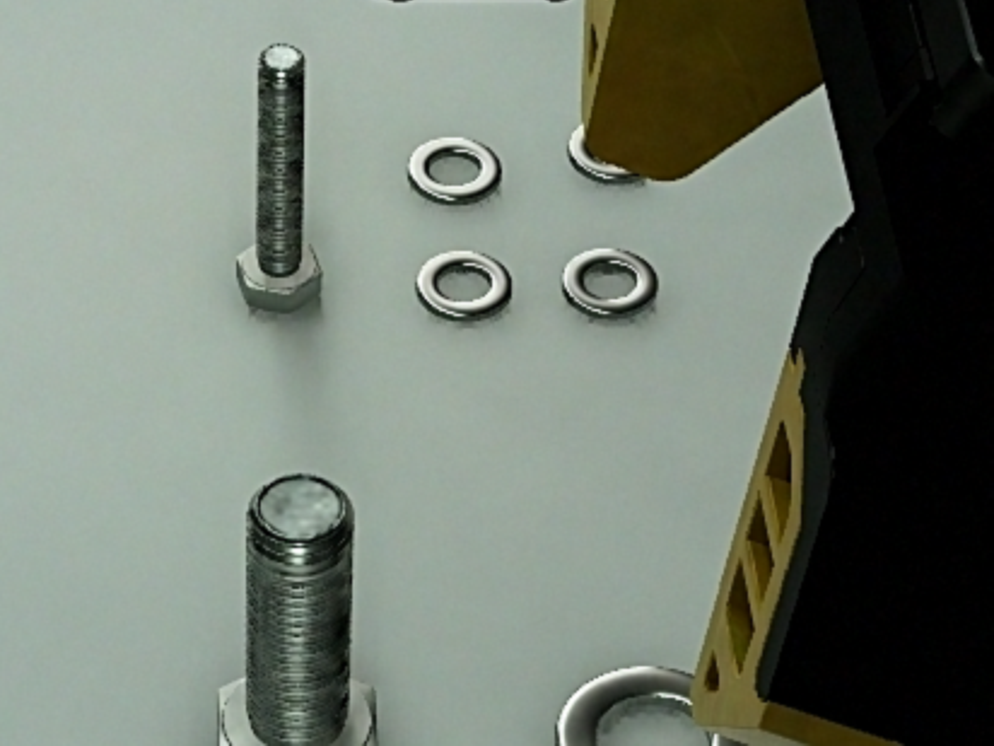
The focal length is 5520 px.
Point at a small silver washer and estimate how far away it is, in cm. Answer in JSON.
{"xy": [640, 302], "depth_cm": 112.8}
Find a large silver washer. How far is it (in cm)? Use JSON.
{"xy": [676, 696], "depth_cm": 104.5}
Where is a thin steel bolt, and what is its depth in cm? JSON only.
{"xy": [269, 266], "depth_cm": 112.5}
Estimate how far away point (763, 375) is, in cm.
111.6
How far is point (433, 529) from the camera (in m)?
1.08
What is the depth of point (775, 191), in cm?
115.8
